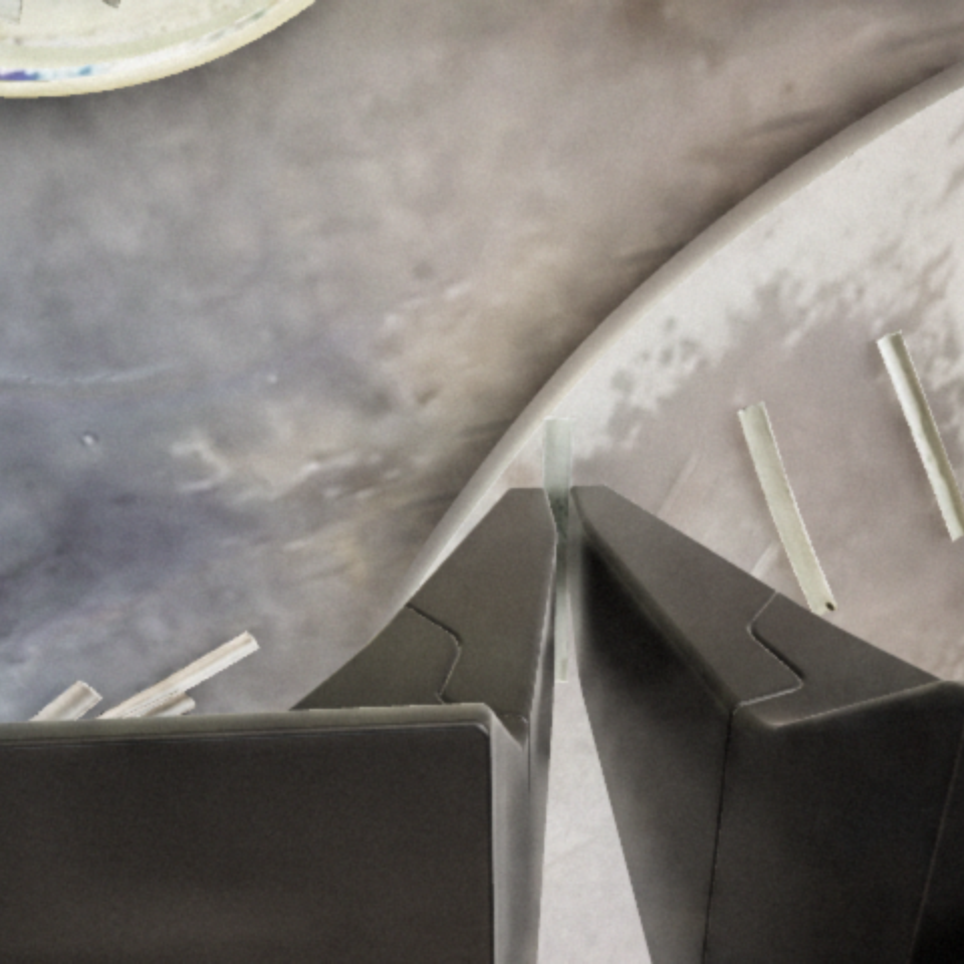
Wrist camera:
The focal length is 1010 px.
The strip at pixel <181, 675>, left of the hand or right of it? Hmm, left.
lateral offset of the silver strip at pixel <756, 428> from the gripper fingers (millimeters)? Estimate: 28 millimeters right.
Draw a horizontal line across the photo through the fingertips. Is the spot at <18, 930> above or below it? The spot at <18, 930> appears below the fingertips in the photo.
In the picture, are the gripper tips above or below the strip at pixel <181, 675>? The gripper tips appear above the strip at pixel <181, 675> in the picture.
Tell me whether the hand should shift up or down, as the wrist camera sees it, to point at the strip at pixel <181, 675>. The gripper should go down.
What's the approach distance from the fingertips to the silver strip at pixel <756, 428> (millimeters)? 18 millimeters ahead.
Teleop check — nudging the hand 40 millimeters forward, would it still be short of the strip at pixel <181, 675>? No
